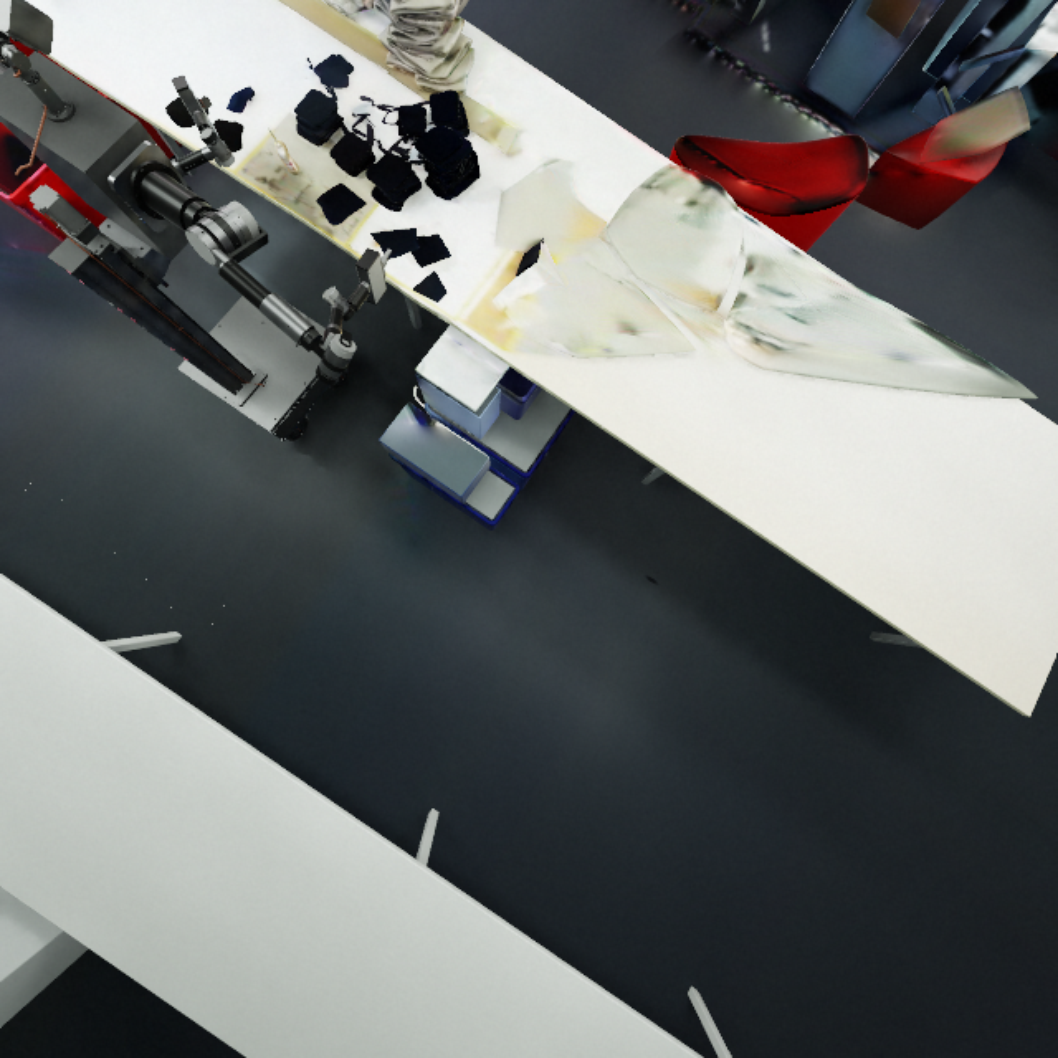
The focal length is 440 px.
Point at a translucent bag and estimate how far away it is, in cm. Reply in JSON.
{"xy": [691, 240], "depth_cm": 181.9}
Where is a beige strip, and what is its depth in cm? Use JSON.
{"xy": [323, 17], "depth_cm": 183.3}
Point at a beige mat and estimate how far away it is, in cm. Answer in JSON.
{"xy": [308, 159], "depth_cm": 174.8}
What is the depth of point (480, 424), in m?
1.848
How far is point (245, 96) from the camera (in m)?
1.751
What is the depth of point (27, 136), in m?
1.040
